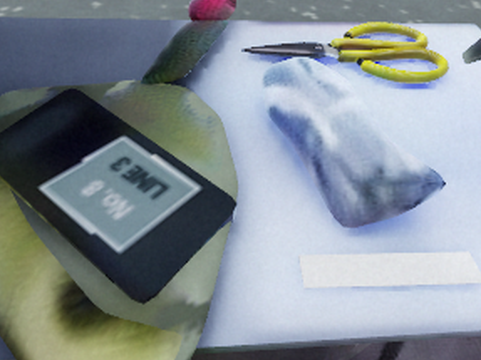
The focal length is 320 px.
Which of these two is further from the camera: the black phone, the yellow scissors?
the yellow scissors
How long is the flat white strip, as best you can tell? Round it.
10 centimetres
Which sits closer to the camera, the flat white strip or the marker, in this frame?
the flat white strip
